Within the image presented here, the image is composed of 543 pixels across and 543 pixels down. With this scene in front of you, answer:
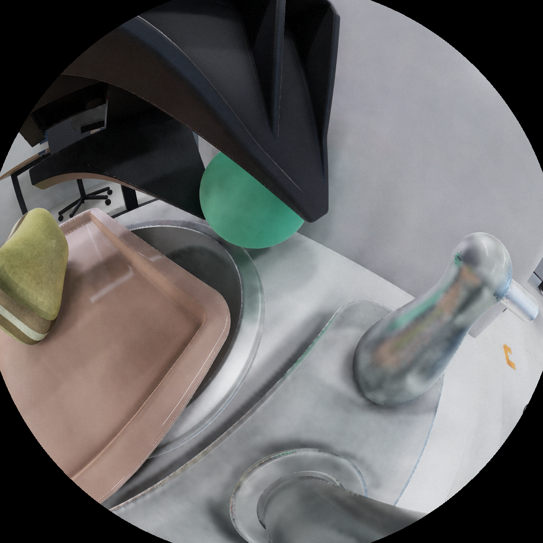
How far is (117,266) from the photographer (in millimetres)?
96

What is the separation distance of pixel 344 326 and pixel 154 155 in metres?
0.126

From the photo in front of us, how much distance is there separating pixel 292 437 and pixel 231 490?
2.2cm

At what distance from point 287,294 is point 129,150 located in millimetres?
116

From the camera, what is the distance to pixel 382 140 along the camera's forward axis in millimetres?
76

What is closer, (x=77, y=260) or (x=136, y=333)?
(x=136, y=333)

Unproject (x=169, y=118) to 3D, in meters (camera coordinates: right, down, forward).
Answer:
(-0.061, -0.092, 0.084)

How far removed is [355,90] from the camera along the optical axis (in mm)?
68

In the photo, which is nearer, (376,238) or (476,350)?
(376,238)

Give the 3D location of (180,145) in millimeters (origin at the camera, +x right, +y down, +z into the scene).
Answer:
(-54, -75, 93)

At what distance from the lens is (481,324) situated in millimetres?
73

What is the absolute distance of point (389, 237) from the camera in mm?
101

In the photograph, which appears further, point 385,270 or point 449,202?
point 385,270

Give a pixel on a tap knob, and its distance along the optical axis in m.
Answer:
(398, 369), 0.036 m

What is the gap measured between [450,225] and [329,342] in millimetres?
88

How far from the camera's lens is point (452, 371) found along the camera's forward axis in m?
0.064

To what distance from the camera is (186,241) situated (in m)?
0.144

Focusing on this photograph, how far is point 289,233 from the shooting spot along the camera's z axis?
9.4 centimetres
